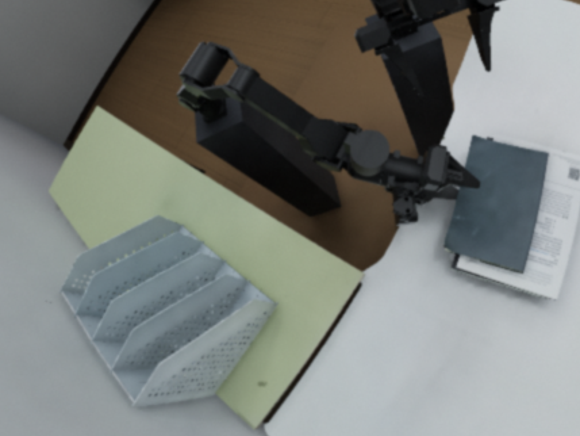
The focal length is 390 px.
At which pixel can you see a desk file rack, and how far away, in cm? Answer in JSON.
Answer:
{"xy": [206, 303], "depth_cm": 75.0}

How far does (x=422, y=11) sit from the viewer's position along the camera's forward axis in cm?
32.4

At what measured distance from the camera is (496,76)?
70.6cm

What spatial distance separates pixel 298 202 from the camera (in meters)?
1.437

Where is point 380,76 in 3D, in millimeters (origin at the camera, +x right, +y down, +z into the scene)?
(414, -622, 1627)

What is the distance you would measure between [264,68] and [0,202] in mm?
1450

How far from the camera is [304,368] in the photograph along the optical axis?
2.396 ft

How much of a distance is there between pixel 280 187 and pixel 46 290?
0.795 meters

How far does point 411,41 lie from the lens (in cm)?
75.7

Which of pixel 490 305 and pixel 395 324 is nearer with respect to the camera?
pixel 490 305

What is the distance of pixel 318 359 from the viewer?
0.734m

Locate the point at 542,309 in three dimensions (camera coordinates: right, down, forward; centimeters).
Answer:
(44.4, 17.1, 57.6)

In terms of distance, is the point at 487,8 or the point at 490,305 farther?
the point at 490,305

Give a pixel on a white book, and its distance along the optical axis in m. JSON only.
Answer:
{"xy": [556, 220], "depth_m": 0.555}

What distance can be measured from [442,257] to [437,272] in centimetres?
2.9

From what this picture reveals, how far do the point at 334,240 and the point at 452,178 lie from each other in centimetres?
99.6

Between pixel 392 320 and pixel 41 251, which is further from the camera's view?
pixel 41 251

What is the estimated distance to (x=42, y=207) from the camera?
117.8cm

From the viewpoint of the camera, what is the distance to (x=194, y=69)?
0.566 m

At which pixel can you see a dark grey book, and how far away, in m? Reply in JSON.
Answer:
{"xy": [487, 224], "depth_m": 0.596}
